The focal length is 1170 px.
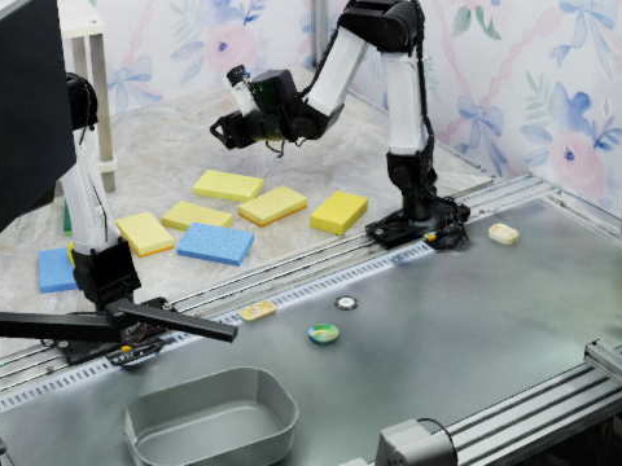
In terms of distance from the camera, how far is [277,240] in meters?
2.134

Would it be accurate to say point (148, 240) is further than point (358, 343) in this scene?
Yes

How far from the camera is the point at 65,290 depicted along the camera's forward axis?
199.5 cm

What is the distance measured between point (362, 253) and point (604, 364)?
0.491m

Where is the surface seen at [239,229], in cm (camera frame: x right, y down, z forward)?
(-13.3, -0.6, 216.5)

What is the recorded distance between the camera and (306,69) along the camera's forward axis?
2.808m

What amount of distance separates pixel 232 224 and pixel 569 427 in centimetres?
76.6

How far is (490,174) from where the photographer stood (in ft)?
7.802

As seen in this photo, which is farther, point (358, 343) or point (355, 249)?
point (355, 249)

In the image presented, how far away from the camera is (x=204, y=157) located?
241.9cm

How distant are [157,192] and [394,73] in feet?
1.835

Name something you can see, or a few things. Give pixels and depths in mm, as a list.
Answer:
- blue sponge (193,246): 2083 mm
- deep yellow sponge (341,205): 2189 mm

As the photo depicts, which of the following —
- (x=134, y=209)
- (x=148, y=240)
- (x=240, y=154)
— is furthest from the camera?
(x=240, y=154)

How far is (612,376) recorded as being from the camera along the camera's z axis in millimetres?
1774

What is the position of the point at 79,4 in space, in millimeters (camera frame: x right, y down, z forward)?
(-434, -429, 2196)

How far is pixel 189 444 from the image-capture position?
1652mm

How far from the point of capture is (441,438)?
114.7 centimetres

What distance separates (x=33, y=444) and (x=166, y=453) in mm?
194
